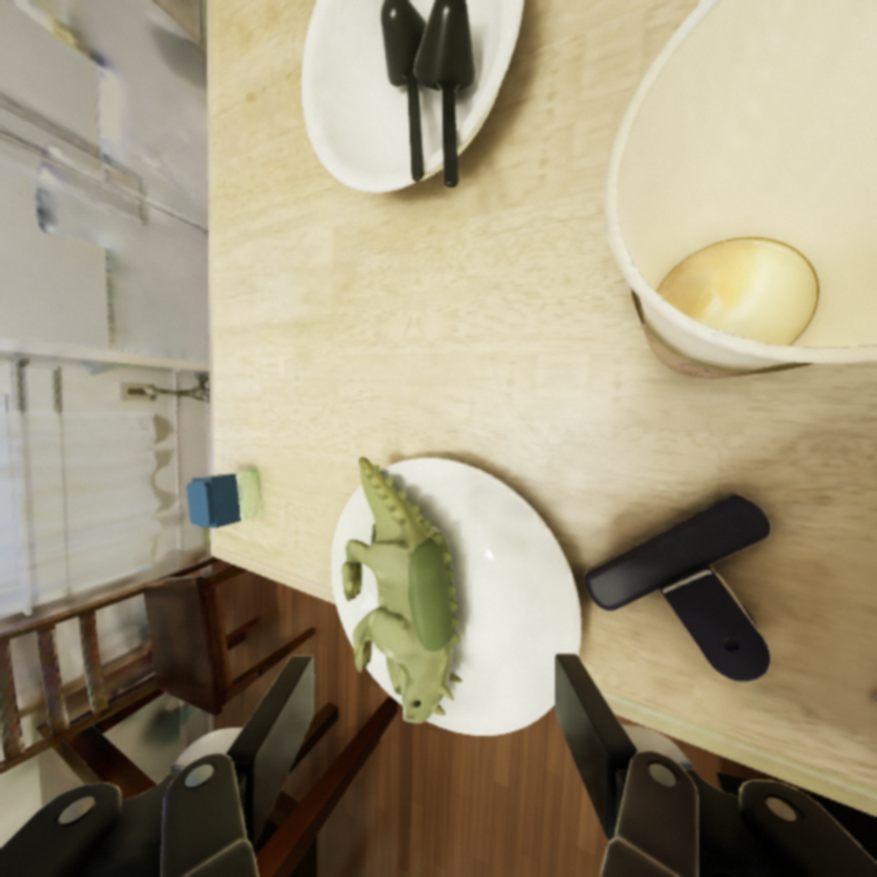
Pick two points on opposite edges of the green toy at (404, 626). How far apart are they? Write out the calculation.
Physical size ≈ 14.6 cm
Opposite edges: (385, 478), (417, 723)
Size in pixels = √((417 - 385)² + (723 - 478)²) = 247 px
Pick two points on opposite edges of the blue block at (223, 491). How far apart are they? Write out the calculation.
Physical size ≈ 4.3 cm
Opposite edges: (221, 474), (228, 524)
Size in pixels = √((228 - 221)² + (524 - 474)²) = 50 px
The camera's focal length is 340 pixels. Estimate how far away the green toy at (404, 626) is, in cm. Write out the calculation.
Depth = focal length · physical size / size in pixels = 340 · 14.6 / 247 = 20.1 cm
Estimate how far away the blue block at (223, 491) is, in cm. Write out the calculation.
Depth = focal length · physical size / size in pixels = 340 · 4.3 / 50 = 29.2 cm
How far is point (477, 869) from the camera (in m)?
1.28
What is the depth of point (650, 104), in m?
0.08
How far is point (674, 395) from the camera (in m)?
0.17
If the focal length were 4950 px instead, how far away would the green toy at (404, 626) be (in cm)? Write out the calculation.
Depth = focal length · physical size / size in pixels = 4950 · 14.6 / 247 = 292.6 cm
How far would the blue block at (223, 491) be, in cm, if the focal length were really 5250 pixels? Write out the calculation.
Depth = focal length · physical size / size in pixels = 5250 · 4.3 / 50 = 451.5 cm
